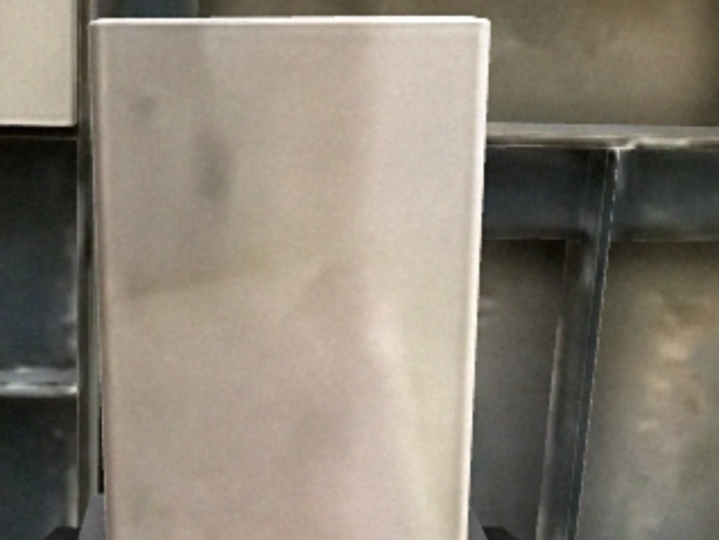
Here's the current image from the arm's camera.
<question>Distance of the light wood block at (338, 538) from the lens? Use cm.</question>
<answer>13.9cm</answer>
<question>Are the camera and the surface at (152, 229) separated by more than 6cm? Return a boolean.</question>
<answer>True</answer>
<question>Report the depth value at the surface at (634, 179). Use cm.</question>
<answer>21.2cm</answer>
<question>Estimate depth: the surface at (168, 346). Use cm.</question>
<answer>12.9cm</answer>
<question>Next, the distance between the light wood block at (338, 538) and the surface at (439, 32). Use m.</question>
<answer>0.065m</answer>
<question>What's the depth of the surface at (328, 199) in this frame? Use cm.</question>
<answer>12.7cm</answer>
